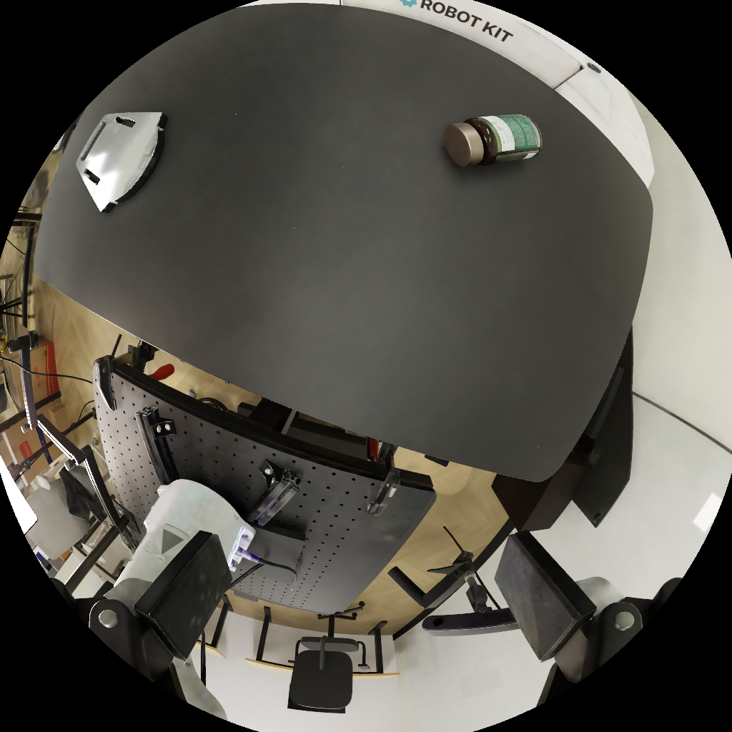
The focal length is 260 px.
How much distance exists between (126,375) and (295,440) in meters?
0.323

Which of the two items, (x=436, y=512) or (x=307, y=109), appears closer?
(x=307, y=109)

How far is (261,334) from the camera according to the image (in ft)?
0.991

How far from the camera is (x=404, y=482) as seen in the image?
374 millimetres

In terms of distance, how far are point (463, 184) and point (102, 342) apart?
1.841m

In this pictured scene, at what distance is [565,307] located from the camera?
30.1 centimetres

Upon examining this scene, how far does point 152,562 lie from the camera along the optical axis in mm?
175

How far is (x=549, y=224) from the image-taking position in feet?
0.872

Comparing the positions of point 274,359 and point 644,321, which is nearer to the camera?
point 274,359

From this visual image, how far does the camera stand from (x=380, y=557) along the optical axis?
423 millimetres

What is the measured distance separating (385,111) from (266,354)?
1.162ft

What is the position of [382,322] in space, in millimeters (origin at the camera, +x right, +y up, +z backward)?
(19, 50, -303)

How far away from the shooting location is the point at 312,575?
1.462 ft

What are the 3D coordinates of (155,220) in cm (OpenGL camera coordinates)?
(-29.8, 20.6, -24.6)

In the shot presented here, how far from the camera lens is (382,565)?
441mm

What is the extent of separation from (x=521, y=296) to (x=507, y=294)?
0.023 m

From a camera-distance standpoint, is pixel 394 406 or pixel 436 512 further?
pixel 436 512
